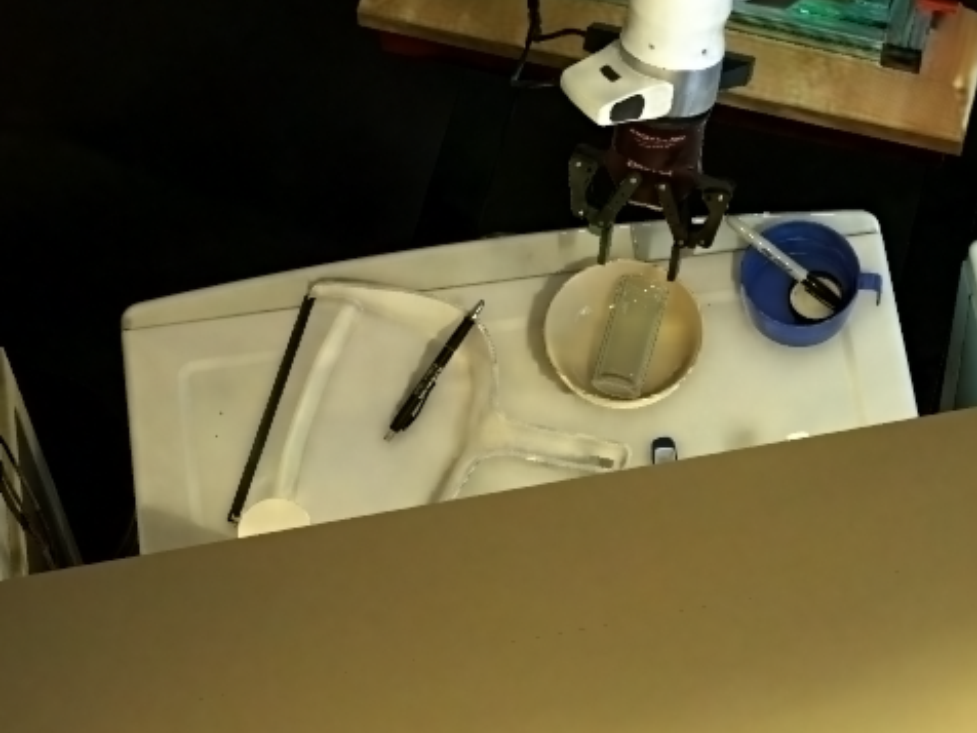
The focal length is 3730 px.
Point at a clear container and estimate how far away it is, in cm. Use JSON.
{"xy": [616, 374], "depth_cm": 321.8}
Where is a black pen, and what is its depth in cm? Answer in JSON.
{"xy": [401, 417], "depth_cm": 323.1}
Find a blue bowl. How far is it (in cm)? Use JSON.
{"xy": [815, 249], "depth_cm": 333.4}
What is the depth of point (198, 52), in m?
4.630
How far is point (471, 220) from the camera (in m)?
4.411
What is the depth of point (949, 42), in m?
3.670
